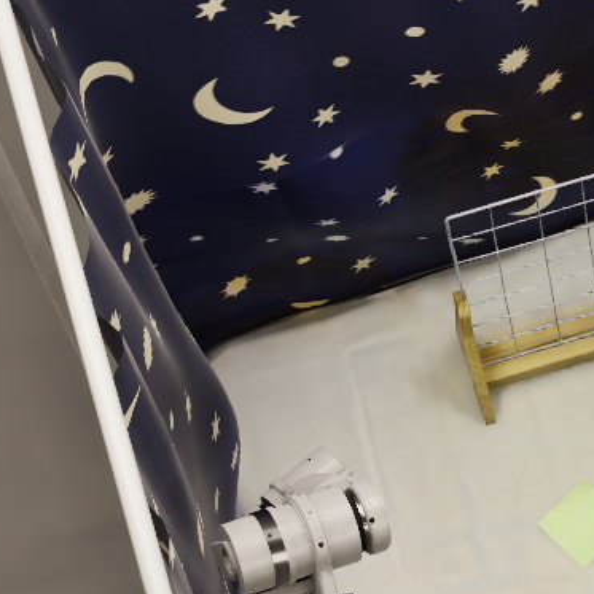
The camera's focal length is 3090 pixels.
Can you tell how far the surface at (562, 535) is from the camera?
1) 6.6 meters 2) 3.5 meters 3) 23.4 meters 4) 12.4 meters
=> 2
Estimate how far from the lens the surface at (241, 545) is.
1) 1.8 meters 2) 1.2 meters 3) 2.7 meters 4) 0.8 meters
=> 3
What's the distance between the surface at (515, 346) and the green sticky note at (570, 527)? Answer in meters. No need to be exact.
=> 0.2 meters
How far would I have to move to get from the surface at (562, 535) to the surface at (274, 550) in a straight line?
1) 1.7 meters 2) 0.9 meters
=> 2
